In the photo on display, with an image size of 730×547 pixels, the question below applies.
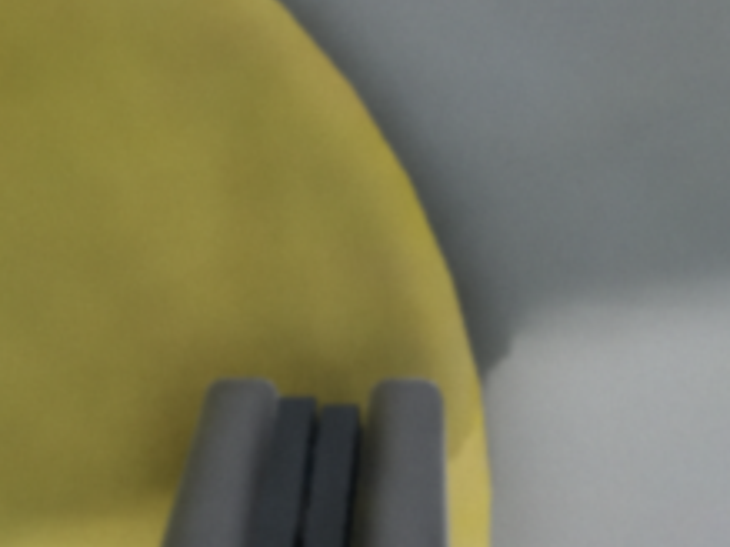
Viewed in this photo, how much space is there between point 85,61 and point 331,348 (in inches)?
0.98

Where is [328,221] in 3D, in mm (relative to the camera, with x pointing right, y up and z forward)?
(-2, 3, 141)

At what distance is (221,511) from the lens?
10.7 centimetres

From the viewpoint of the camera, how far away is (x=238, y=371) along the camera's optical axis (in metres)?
0.140

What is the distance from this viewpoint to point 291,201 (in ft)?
0.461

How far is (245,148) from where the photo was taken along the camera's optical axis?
14.0cm

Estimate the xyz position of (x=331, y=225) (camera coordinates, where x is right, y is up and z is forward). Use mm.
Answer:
(-2, 3, 141)

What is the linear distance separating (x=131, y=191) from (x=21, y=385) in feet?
0.047

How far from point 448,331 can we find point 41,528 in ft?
0.100

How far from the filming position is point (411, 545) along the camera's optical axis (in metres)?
0.105

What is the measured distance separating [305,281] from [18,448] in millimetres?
22

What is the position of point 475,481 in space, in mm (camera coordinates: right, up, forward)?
(8, -15, 147)

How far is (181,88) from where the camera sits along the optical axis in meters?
0.139

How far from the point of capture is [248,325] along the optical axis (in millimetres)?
140

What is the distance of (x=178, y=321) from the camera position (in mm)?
139

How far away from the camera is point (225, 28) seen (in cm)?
14.0

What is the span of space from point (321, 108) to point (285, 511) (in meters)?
0.041
